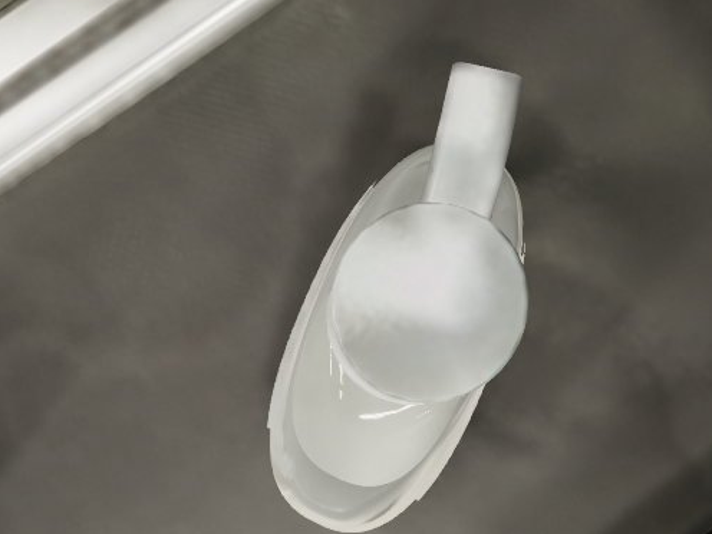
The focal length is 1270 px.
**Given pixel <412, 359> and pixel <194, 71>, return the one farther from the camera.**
pixel <194, 71>

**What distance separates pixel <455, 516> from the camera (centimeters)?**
33.5

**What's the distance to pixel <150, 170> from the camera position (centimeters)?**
34.6

